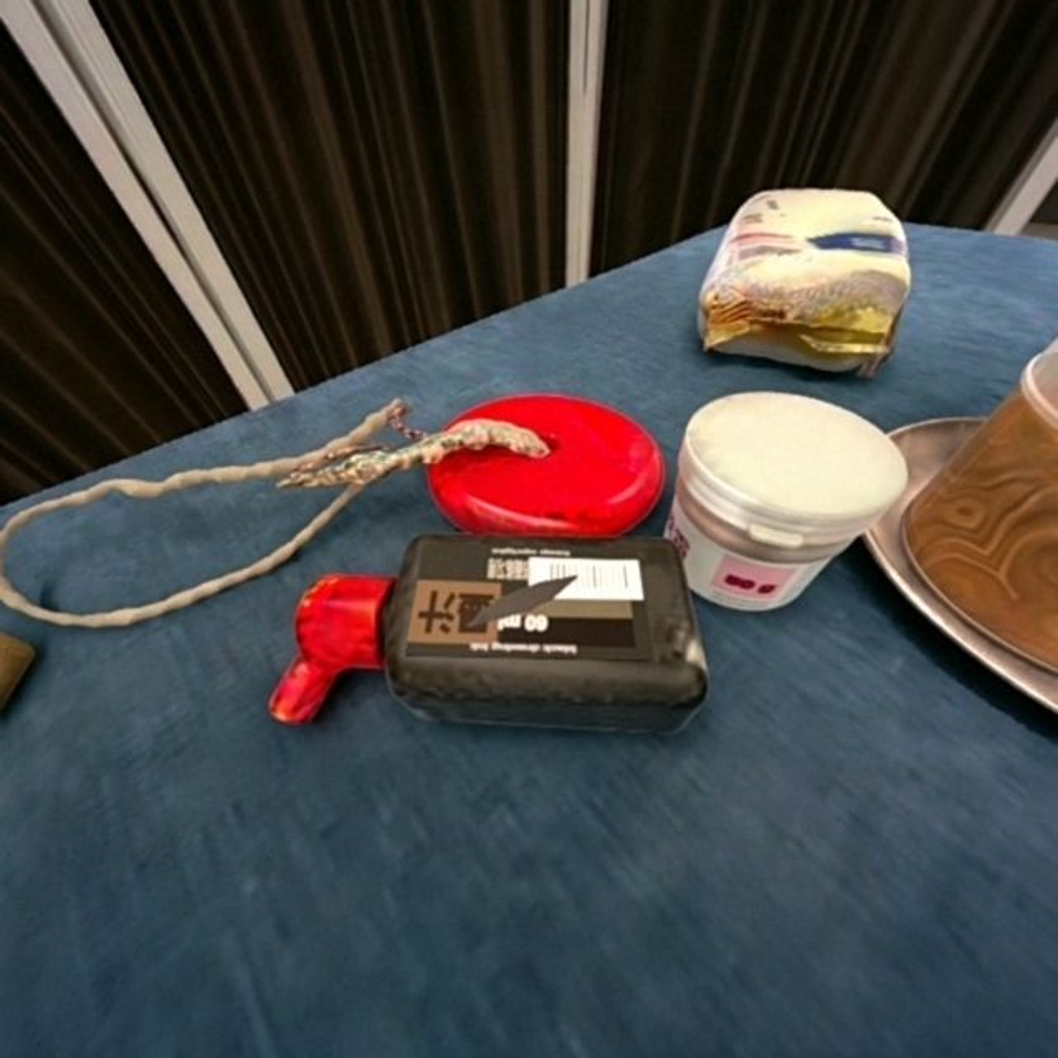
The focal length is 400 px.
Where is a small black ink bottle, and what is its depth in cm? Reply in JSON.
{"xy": [577, 668], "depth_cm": 8.7}
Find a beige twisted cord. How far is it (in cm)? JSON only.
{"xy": [195, 475], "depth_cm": 14.2}
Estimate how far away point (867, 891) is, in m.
0.084
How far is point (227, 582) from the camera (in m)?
0.142
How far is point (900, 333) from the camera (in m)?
0.245
